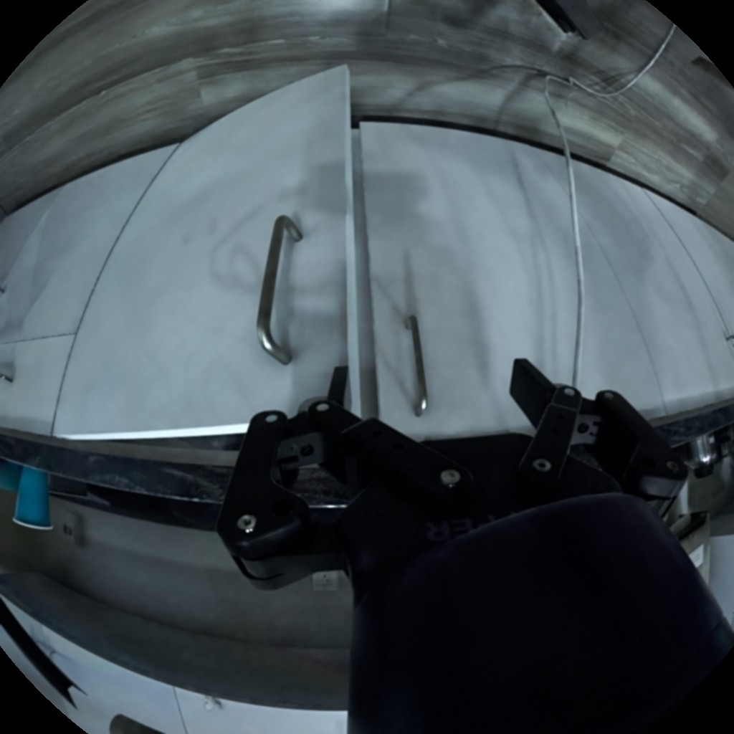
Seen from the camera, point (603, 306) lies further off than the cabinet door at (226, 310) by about 17.6cm.
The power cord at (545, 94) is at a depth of 41.5cm.
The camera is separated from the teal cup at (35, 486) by 33.8cm.
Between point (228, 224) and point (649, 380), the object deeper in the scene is point (649, 380).
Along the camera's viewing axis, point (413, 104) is 61.3cm out.
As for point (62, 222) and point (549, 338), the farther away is point (62, 222).
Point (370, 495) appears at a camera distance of 7.7cm.
